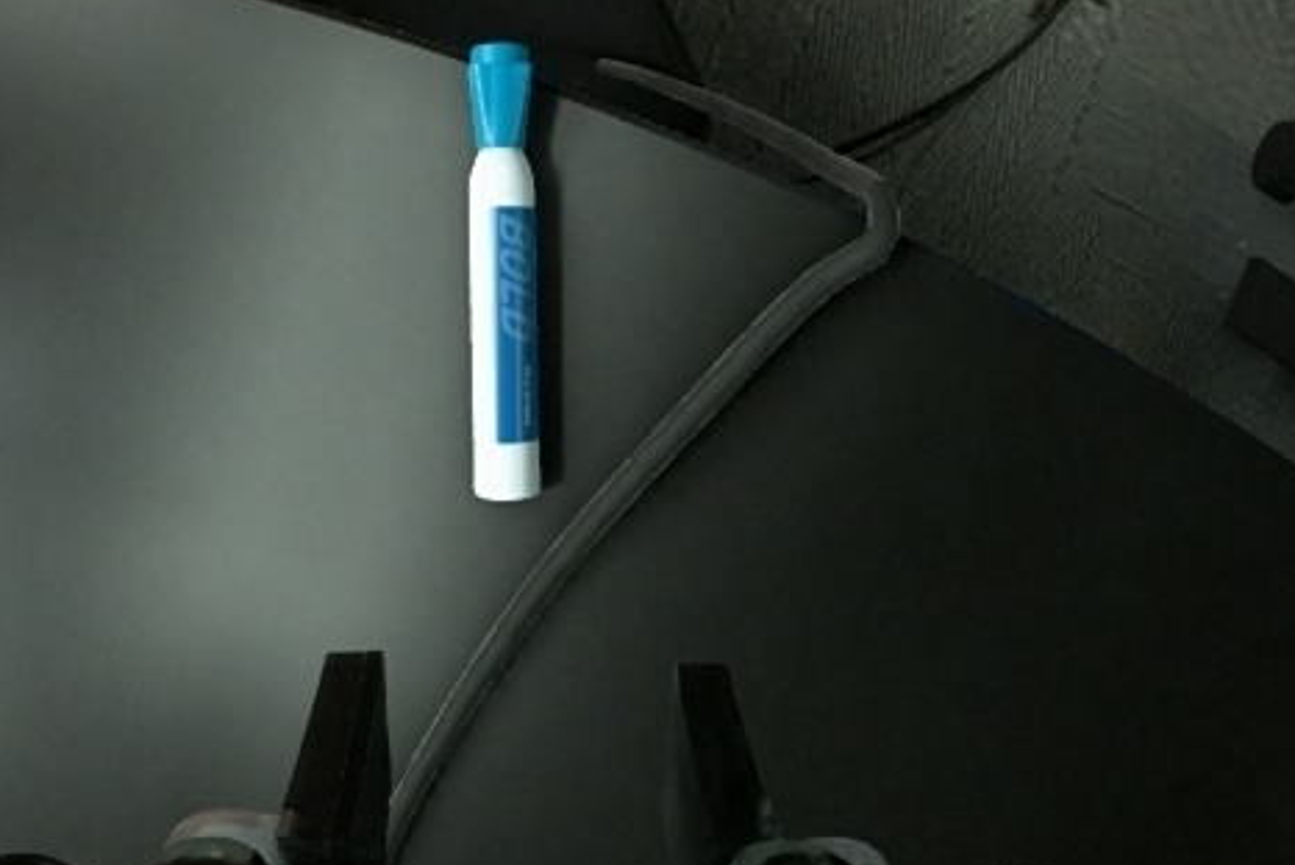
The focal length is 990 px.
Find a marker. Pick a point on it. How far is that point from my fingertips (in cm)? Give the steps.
Where the fingertips would meet: pixel (542, 713), depth ≈ 12.2 cm
Marker: pixel (507, 374), depth ≈ 25.8 cm
Forward = object depth - fingertip depth = 25.8 - 12.2 = 13.6 cm
Right of the fingertips ≈ -0.7 cm
Down from the fingertips ≈ -6.4 cm
Total distance = √(forward² + right² + down²) = √(13.6² + (-0.7)² + (-6.4)²) = 15.0 cm
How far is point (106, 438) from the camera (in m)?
0.314
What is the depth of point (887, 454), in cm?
25.7
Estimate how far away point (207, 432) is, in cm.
30.4
